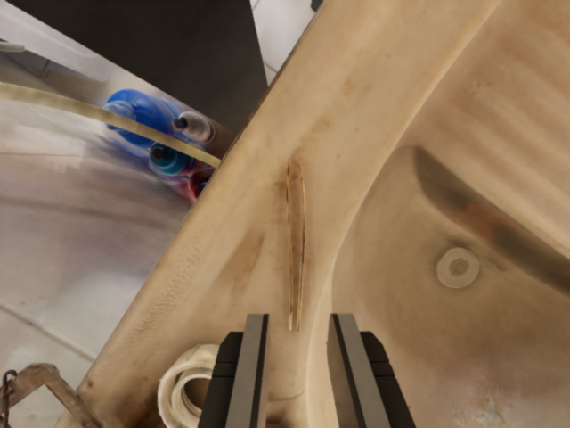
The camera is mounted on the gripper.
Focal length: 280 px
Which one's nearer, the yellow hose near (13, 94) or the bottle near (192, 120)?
yellow hose
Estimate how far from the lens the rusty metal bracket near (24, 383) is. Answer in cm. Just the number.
14.1
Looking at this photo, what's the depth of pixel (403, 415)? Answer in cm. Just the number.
6.5
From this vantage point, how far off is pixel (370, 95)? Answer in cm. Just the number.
12.9
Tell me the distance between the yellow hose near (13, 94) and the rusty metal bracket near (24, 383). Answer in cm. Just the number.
32.0
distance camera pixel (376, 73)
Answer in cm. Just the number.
12.7
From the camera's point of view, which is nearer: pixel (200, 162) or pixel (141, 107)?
pixel (141, 107)
